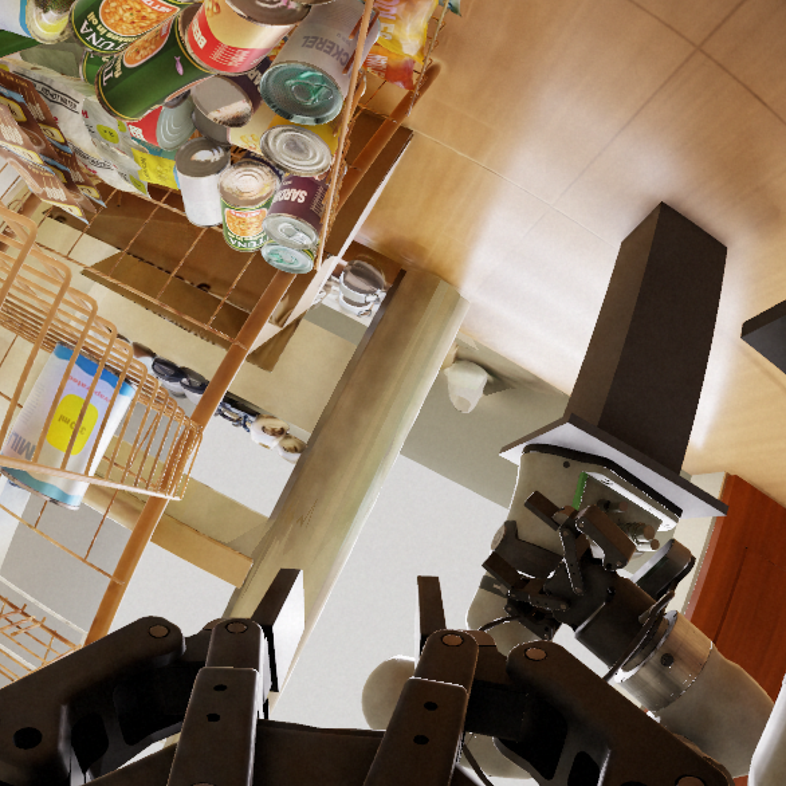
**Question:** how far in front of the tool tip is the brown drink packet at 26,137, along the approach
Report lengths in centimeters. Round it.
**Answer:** Only counting the approach direction, the brown drink packet at 26,137 is forward of the fingertip plane by 17 centimeters.

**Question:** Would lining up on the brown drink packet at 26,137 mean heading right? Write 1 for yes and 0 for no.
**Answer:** 0

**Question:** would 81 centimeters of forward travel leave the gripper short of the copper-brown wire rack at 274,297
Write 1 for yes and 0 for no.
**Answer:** 0

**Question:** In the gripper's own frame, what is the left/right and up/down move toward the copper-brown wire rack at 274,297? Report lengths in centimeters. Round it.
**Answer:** The in-plane displacement from the gripper axis to the copper-brown wire rack at 274,297 amounts to 12 centimeters left and 14 centimeters up.

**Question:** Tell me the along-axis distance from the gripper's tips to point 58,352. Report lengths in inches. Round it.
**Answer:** Along the gripper's pointing direction, point 58,352 lies ahead of the fingertips by 6 inches.

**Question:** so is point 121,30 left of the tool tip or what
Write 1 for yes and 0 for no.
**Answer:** 1

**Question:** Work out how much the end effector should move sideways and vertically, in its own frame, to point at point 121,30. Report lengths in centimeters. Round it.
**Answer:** To center point 121,30 on the tool axis, the gripper moves 15 centimeters left and 28 centimeters up.

